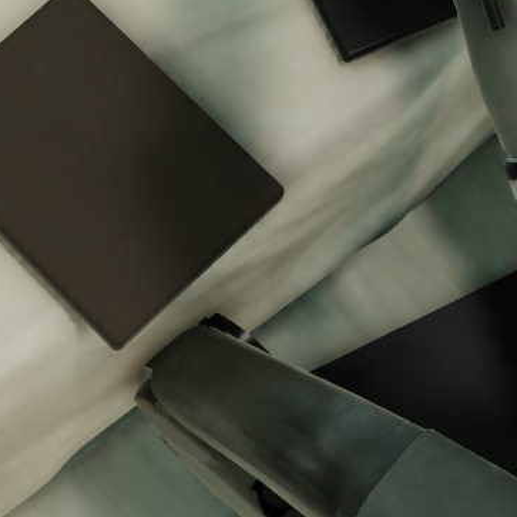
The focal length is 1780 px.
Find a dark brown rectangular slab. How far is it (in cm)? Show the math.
Position in the image: (67, 178)
Endpoints: (10, 244), (175, 82)
Span in the image = √((175 - 10)² + (244 - 82)²) = 231 px
True span ≈ 15.0 cm
Depth = focal length · true span / span in the image = 1780 · 15.0 / 231 = 115.6 cm
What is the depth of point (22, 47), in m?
1.15
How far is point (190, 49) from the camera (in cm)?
117.4
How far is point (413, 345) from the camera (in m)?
1.55
